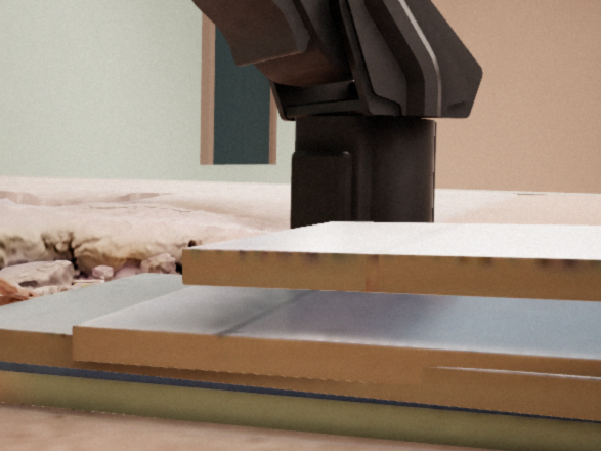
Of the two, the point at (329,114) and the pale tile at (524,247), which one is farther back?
The point at (329,114)
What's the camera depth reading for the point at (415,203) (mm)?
380 millimeters
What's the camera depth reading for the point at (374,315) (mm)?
206 millimeters
